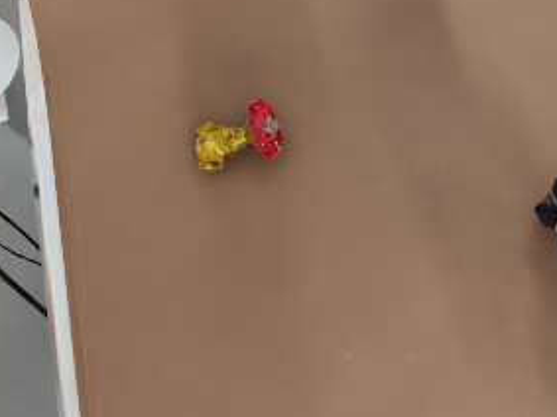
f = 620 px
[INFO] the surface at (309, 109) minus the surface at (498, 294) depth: 8.1 centimetres.
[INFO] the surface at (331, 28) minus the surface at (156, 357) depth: 8.1 centimetres.
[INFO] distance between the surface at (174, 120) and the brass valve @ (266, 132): 11.0 centimetres.
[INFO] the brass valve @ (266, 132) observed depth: 53.6 centimetres.
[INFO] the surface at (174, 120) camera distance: 59.8 centimetres.
